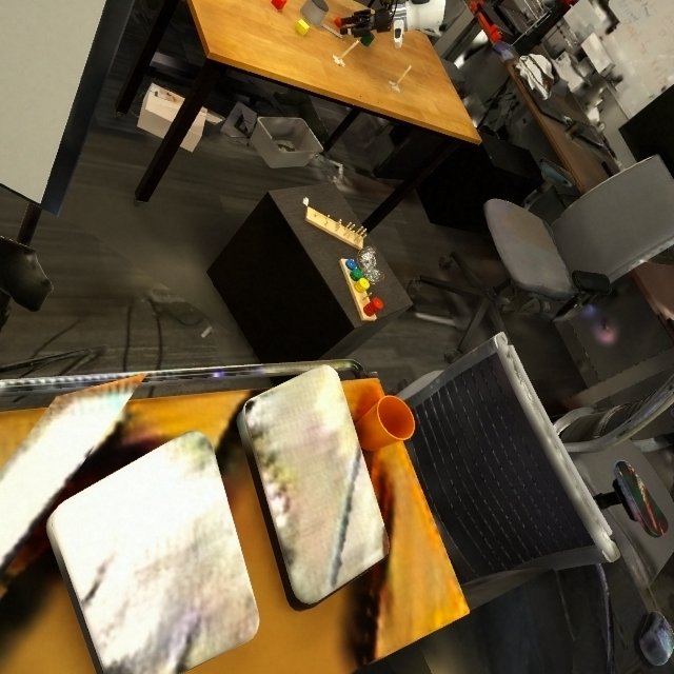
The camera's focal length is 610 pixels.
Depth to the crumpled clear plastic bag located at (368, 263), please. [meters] ~1.92 m
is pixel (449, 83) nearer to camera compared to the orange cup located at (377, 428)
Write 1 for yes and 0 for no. 0
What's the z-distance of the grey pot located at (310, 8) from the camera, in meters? ~1.99 m
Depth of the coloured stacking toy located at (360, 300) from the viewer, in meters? ~1.84 m
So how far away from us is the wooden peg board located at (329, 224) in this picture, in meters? ~1.93 m
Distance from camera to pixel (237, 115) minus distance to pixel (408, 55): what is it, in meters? ~0.36 m
